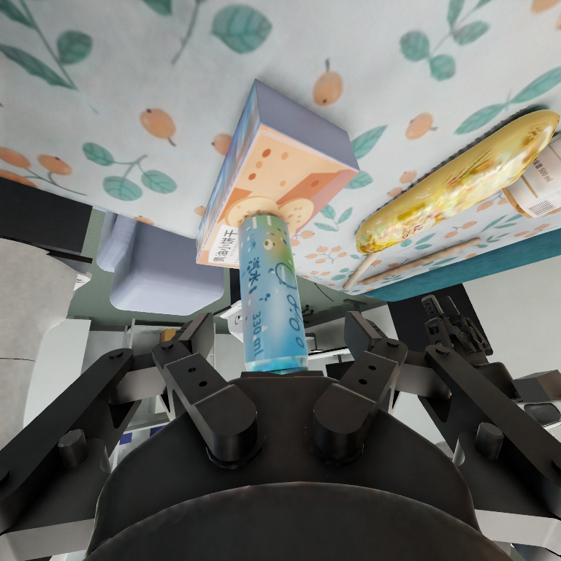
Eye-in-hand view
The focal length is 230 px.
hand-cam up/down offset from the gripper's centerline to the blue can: Up: 0.6 cm
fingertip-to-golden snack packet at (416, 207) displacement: Right: 16.7 cm / up: 8.0 cm / forward: 14.2 cm
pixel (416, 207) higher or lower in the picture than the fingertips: Higher
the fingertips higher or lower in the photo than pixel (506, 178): Lower
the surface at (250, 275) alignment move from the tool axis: Left: 2.4 cm / up: 2.0 cm
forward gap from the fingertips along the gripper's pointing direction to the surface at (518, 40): 5.3 cm
